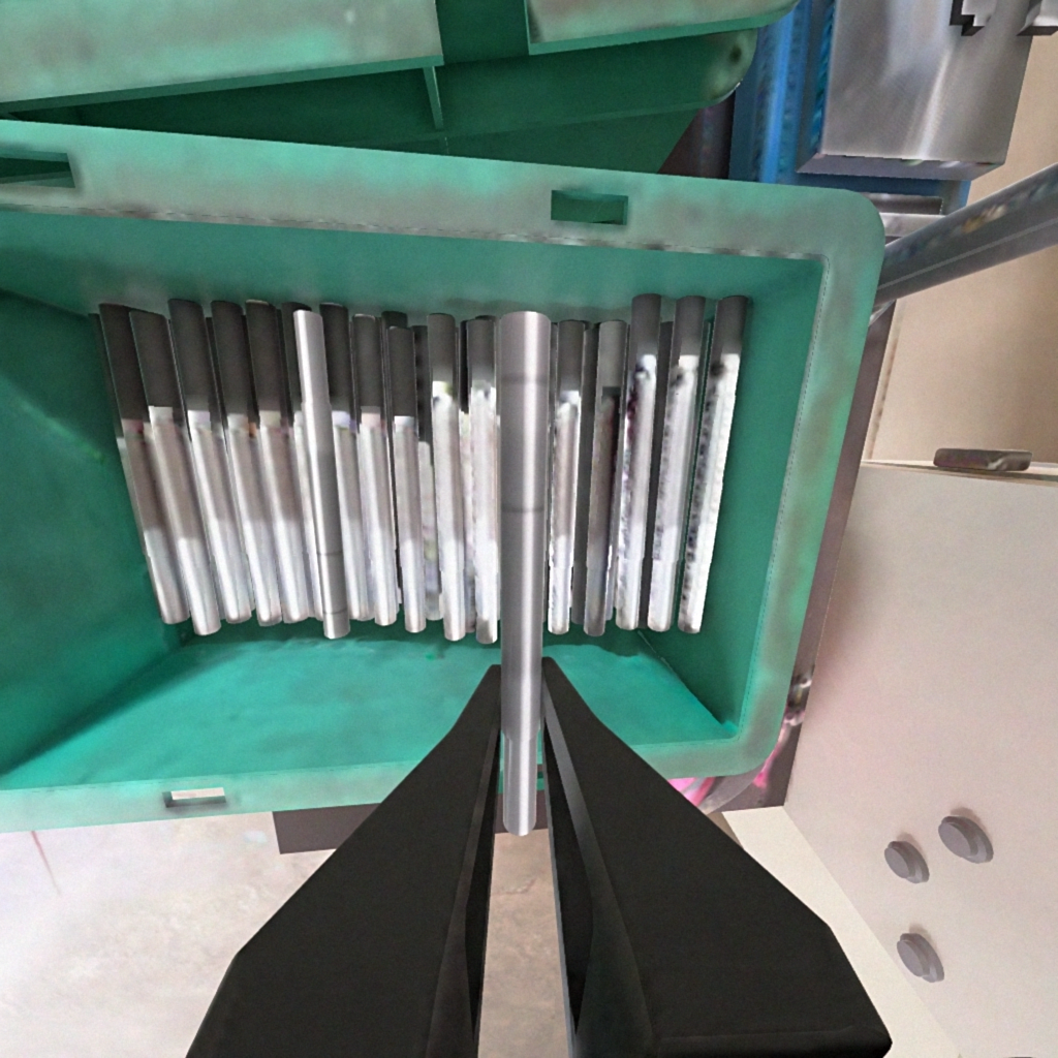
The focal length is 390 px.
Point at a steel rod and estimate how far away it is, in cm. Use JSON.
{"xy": [531, 393], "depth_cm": 8.3}
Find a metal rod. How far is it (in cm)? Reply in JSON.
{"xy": [322, 416], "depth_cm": 15.9}
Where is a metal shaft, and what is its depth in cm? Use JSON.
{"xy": [691, 335], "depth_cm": 14.8}
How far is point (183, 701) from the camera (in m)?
0.18
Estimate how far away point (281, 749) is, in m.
0.15
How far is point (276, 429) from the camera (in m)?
0.17
